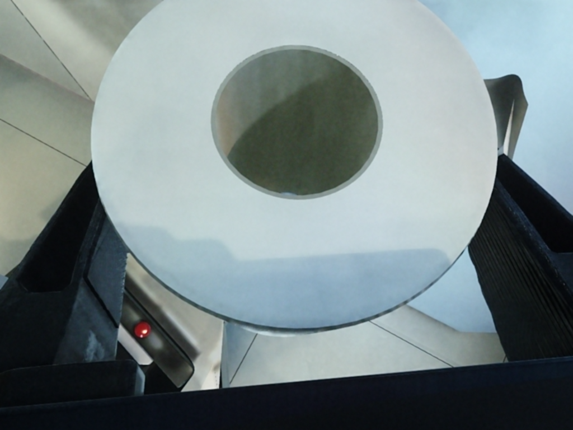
For this image, determine the depth of the white paper roll at (182,188). Report lengths in centimetres. 8.8
When you look at this photo, can you tell me which of the two, pixel (155,336) or pixel (29,119), is positioned farther away from the camera that took it? pixel (29,119)
The white paper roll at (182,188) to pixel (333,9), how far in centimetres? 5.7
Kindly provide the distance between pixel (186,139) and pixel (155,336). Report lengths in centimetres. 84.4
